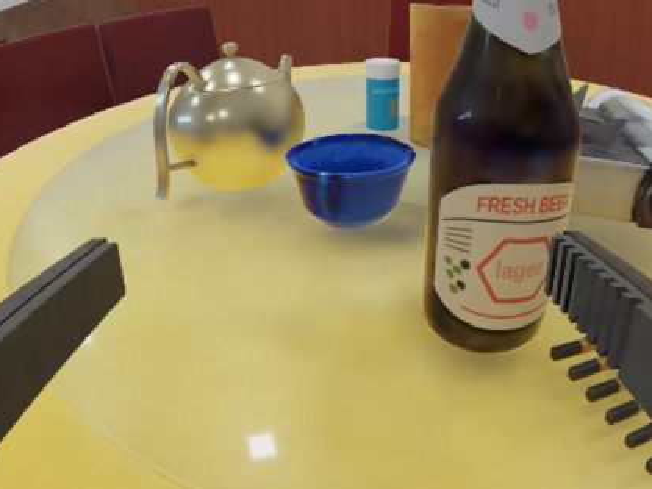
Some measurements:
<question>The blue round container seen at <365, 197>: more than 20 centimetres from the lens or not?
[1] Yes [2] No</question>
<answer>1</answer>
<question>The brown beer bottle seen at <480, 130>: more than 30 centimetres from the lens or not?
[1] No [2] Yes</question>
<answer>1</answer>
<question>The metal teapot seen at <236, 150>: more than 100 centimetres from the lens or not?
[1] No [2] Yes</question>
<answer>1</answer>
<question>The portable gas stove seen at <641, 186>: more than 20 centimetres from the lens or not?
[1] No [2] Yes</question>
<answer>2</answer>
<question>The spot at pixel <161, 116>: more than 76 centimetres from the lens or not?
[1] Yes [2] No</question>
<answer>2</answer>
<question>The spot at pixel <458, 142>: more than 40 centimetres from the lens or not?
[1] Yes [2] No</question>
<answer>2</answer>
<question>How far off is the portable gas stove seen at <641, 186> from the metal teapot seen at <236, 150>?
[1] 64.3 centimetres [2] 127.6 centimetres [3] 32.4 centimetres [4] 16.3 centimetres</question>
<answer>3</answer>
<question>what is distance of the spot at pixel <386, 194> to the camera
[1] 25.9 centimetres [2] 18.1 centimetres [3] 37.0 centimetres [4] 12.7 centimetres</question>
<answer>3</answer>
